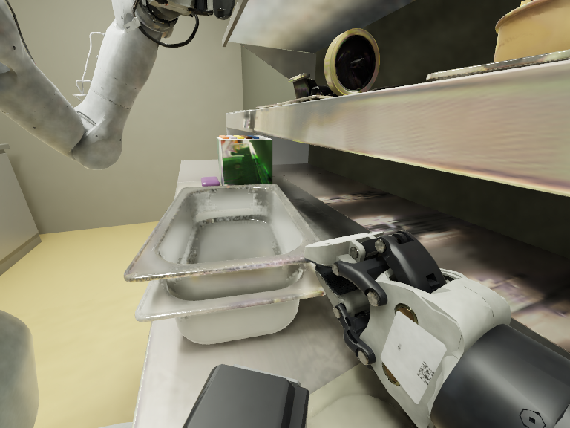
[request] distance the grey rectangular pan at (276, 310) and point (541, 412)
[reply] 18.2 cm.
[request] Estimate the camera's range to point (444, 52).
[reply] 56.6 cm.
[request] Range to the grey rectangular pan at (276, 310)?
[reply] 22.9 cm.
